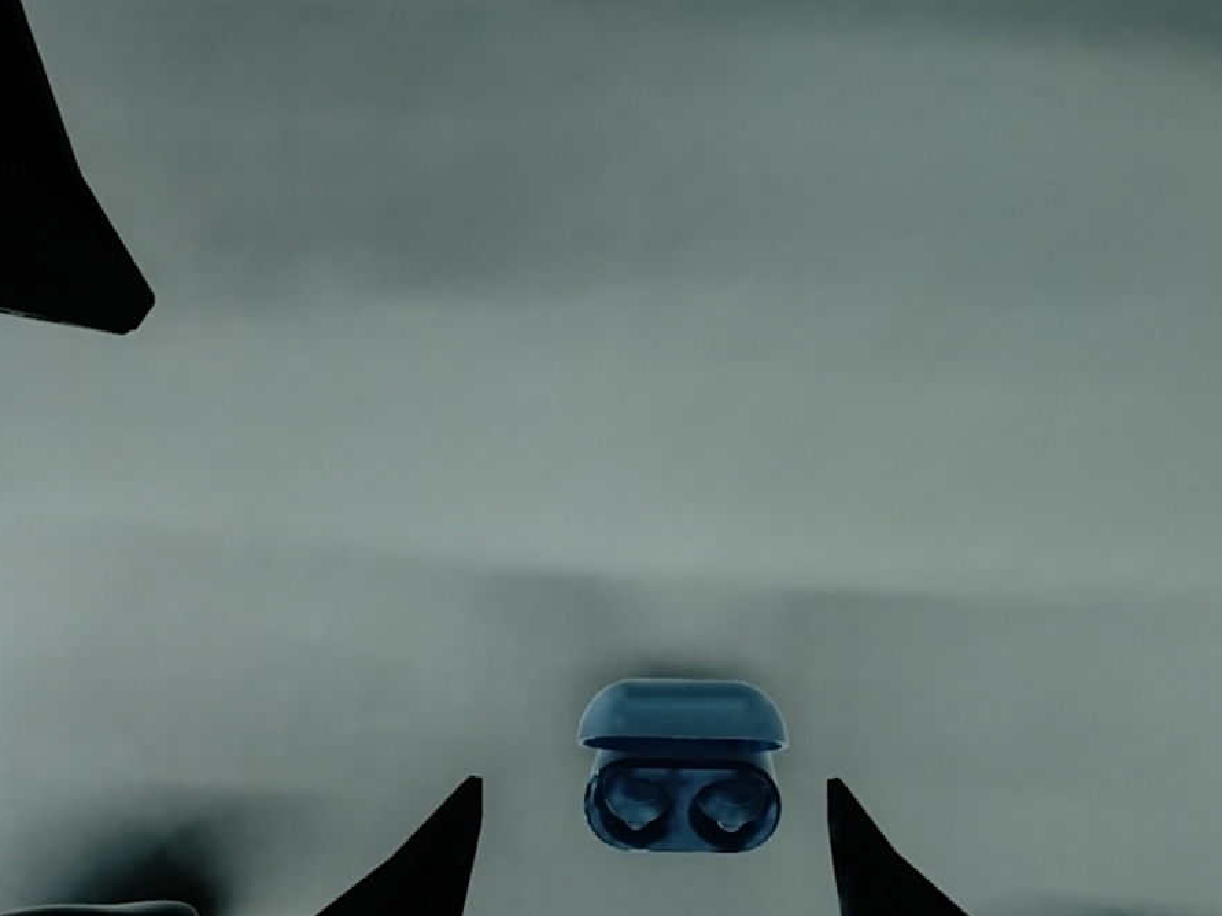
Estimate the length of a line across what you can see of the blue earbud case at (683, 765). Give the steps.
Actual span ~ 4.2 cm
Edge pixels: (593, 763), (773, 767)
Span in the image = sqrt((773 - 593)**2 + (767 - 763)**2) = 180 px
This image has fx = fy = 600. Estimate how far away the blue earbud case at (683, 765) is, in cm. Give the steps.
Distance from the camera = focal length * actual span / span in the image = 600 * 4.2 / 180 = 14.0 cm
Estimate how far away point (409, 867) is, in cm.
10.8
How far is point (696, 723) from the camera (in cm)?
12.3
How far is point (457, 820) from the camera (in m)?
0.12
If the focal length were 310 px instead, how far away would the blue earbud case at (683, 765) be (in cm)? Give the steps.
Distance from the camera = focal length * actual span / span in the image = 310 * 4.2 / 180 = 7.2 cm
